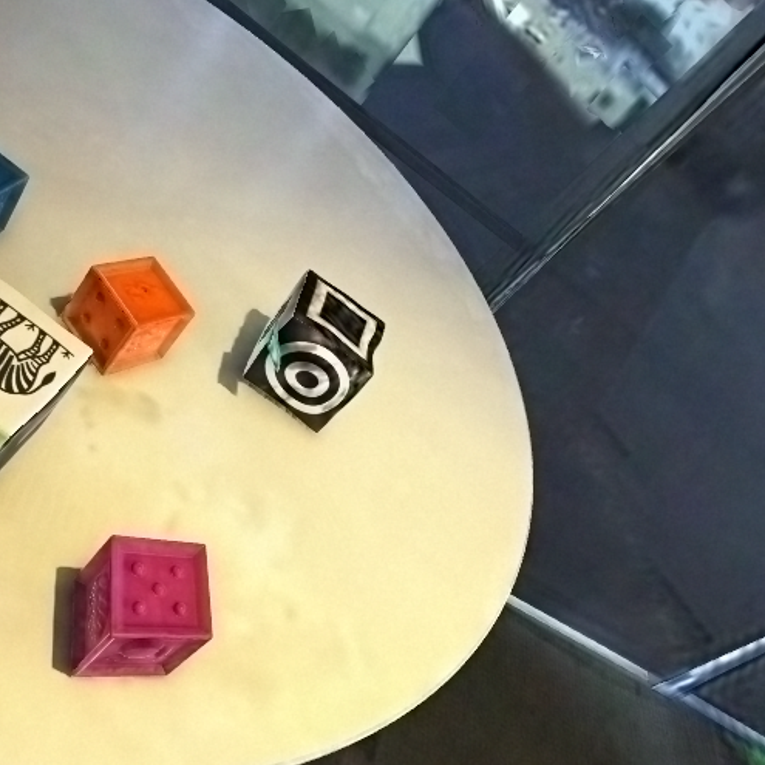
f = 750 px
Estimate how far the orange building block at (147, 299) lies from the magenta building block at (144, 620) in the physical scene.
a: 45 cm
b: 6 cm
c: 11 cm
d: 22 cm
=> d
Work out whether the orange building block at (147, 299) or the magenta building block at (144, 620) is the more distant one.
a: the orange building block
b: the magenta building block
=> a
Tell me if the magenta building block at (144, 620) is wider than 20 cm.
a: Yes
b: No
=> b
